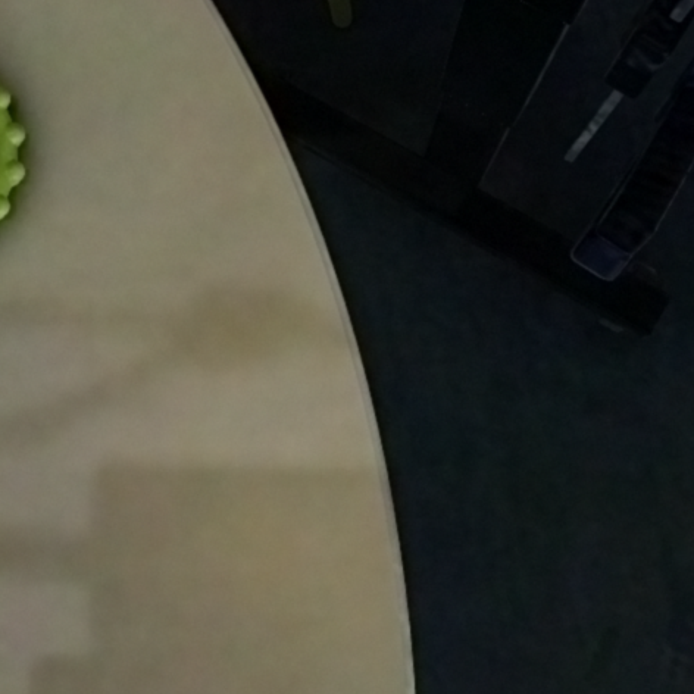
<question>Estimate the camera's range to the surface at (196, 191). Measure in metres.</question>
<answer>~0.334m</answer>
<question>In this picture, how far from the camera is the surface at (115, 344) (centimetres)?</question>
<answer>~32.9cm</answer>
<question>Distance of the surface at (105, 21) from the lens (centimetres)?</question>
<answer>~34.1cm</answer>
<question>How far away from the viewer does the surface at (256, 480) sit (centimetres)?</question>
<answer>~32.4cm</answer>
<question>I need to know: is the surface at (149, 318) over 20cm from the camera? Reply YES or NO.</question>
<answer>YES</answer>
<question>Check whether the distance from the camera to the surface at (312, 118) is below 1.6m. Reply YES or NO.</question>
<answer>YES</answer>
